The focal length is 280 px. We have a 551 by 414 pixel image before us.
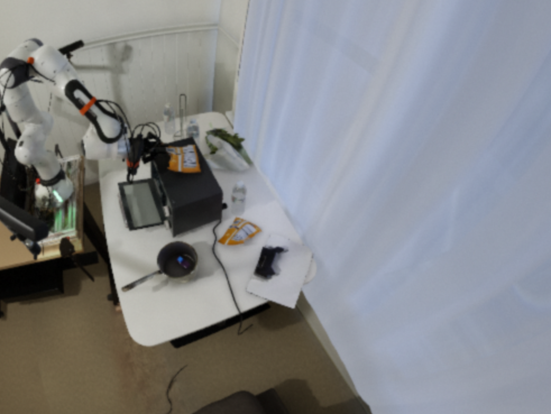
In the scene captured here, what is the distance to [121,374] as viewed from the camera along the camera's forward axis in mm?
1308

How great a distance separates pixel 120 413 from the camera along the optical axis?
3.800ft

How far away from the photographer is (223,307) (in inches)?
38.97

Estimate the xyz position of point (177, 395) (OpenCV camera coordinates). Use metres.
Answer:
(-0.567, 1.086, 1.315)

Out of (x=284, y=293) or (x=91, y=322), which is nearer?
(x=284, y=293)

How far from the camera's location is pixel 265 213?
1285 mm

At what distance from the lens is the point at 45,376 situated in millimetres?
1132

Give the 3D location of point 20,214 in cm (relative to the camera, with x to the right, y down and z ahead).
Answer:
(-46.0, 2.3, 36.6)

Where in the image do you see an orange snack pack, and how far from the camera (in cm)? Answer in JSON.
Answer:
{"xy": [178, 157], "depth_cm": 106.3}

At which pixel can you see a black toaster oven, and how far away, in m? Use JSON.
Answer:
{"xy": [146, 201], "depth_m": 1.159}

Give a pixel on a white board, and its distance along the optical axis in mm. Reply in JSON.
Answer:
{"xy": [275, 291], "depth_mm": 1061}

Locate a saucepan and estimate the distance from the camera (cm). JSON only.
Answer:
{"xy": [182, 274], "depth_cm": 103.5}

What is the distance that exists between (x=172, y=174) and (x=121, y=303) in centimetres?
54.0

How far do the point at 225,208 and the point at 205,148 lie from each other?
0.444 meters

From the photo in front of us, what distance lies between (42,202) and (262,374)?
1.480 metres

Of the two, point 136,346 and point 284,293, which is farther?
point 136,346

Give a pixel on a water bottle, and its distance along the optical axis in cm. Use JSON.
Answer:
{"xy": [240, 205], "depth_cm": 118.2}

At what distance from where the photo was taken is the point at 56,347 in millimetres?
1272

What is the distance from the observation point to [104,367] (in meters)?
1.302

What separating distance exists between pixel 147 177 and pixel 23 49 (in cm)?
84.4

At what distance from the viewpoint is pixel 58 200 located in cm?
100.8

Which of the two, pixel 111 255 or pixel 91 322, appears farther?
pixel 91 322
